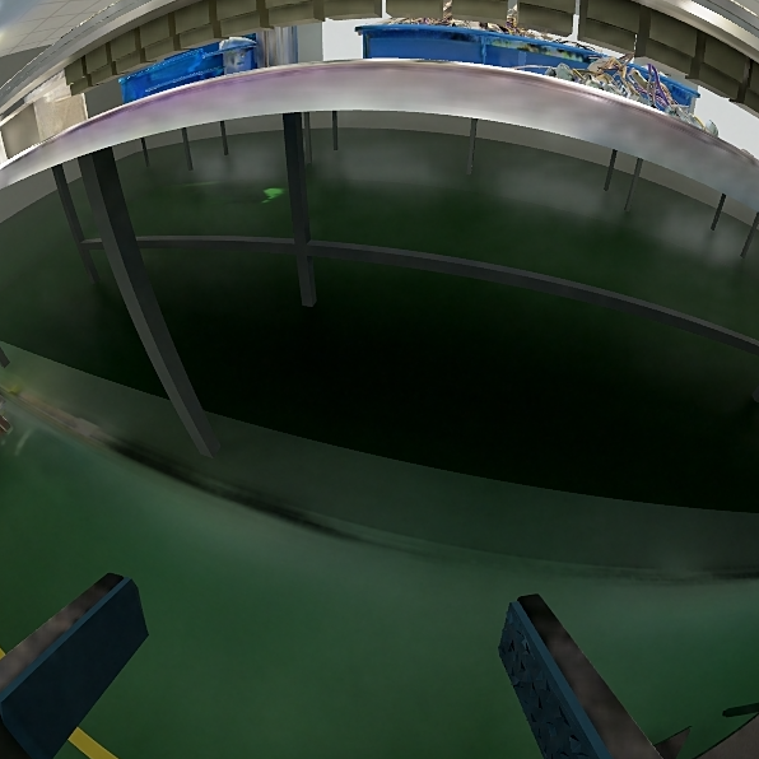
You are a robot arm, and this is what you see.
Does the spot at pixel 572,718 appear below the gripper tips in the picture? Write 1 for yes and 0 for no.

1.

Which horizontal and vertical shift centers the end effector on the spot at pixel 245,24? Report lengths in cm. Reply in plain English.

Move 9.7 cm to the left and 36.9 cm up.

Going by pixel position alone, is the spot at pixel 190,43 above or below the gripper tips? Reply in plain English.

The spot at pixel 190,43 appears above the gripper tips in the image.

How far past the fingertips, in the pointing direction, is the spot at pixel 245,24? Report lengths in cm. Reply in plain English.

The spot at pixel 245,24 is 15.8 cm ahead.

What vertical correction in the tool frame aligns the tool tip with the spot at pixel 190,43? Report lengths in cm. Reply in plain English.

37.8 cm up in the tool frame.

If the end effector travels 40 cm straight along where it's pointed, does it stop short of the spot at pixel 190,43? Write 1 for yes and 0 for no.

0

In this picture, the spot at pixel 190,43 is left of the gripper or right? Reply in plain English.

Going by the photo, left.

